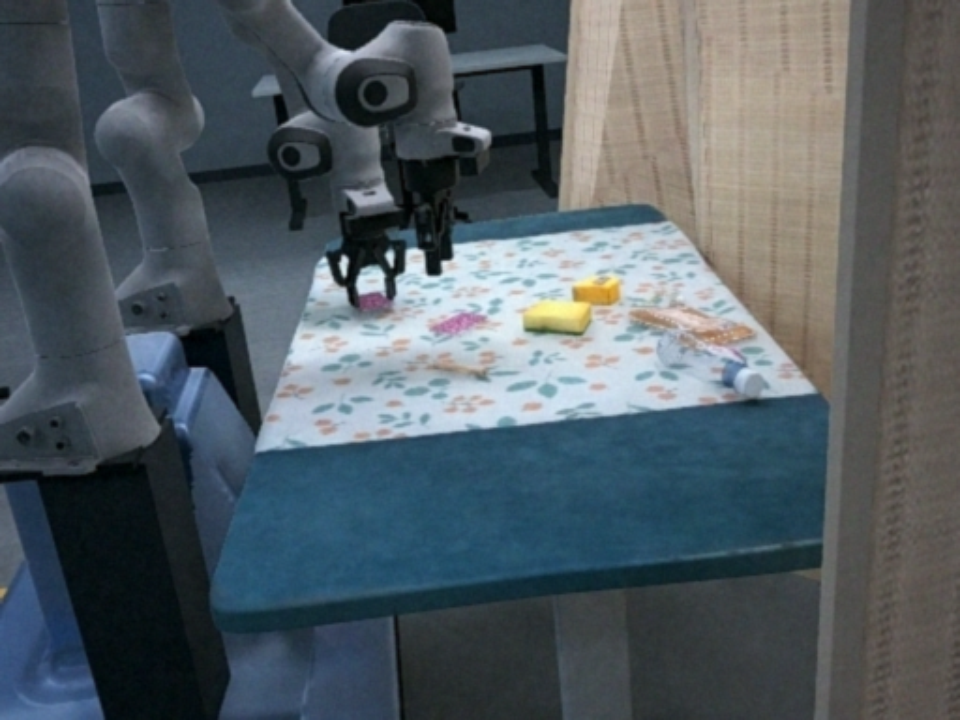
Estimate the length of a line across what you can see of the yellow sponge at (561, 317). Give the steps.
Real size ~ 10.2 cm
Endpoints: (523, 315), (590, 319)
Size in pixels = sqrt((590 - 523)**2 + (319 - 315)**2) = 67 px
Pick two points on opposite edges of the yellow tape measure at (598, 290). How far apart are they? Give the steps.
Real size ~ 7.7 cm
Endpoints: (572, 290), (620, 290)
Size in pixels = 620 - 572 = 48 px
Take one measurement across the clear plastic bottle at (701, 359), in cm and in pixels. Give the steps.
Real size ~ 5.0 cm
Endpoints: (694, 378), (708, 342)
Size in pixels = sqrt((708 - 694)**2 + (378 - 342)**2) = 39 px
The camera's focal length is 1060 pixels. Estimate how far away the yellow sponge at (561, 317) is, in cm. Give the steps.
Distance from the camera = focal length * real size / size in pixels = 1060 * 10.2 / 67 = 161.4 cm
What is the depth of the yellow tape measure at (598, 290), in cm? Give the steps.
Distance from the camera = focal length * real size / size in pixels = 1060 * 7.7 / 48 = 170.0 cm
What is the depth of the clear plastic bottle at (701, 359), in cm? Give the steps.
Distance from the camera = focal length * real size / size in pixels = 1060 * 5.0 / 39 = 135.9 cm
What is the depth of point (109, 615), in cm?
140.6
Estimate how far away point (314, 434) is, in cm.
135.3
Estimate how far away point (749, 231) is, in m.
1.961
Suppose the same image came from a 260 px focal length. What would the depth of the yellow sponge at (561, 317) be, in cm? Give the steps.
Distance from the camera = focal length * real size / size in pixels = 260 * 10.2 / 67 = 39.6 cm
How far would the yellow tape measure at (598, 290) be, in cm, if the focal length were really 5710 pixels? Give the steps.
Distance from the camera = focal length * real size / size in pixels = 5710 * 7.7 / 48 = 916.0 cm
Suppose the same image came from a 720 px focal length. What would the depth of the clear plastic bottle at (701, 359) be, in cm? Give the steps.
Distance from the camera = focal length * real size / size in pixels = 720 * 5.0 / 39 = 92.3 cm
